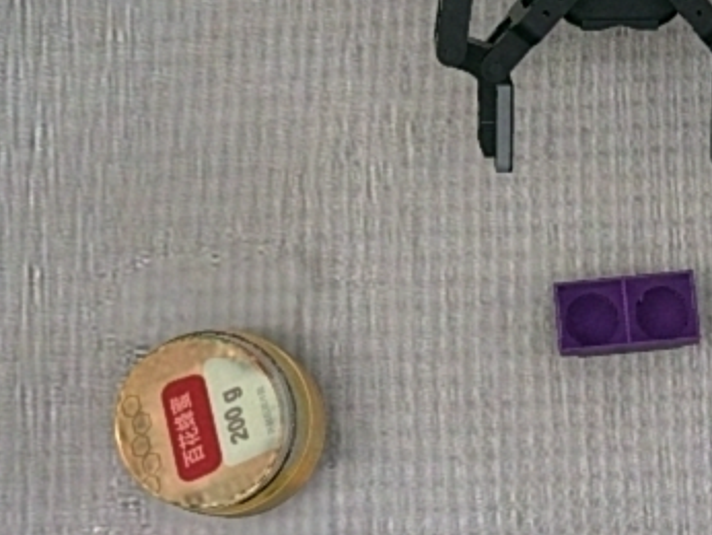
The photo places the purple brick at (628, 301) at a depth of 834 millimeters.
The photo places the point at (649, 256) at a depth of 859 millimeters.
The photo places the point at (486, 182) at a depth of 877 millimeters.
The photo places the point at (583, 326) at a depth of 852 millimeters.
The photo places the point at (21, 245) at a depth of 907 millimeters.
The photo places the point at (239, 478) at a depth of 799 millimeters.
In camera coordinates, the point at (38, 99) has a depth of 918 millimeters.
